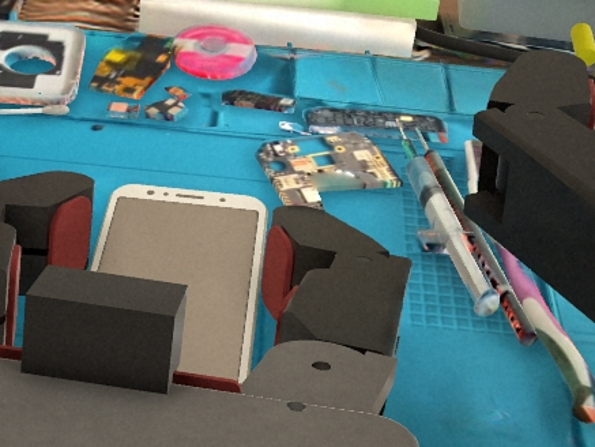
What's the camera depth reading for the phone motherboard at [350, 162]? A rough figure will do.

23 inches

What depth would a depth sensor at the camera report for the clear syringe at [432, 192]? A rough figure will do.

22 inches

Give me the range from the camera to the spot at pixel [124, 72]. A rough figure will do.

25 inches

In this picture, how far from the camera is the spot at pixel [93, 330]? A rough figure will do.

12 inches

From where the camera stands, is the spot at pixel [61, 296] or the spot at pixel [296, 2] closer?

the spot at pixel [61, 296]

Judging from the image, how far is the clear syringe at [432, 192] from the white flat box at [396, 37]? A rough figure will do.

6 inches

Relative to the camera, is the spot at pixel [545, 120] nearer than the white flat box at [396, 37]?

yes

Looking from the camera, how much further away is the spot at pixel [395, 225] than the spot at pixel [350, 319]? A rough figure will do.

7 inches

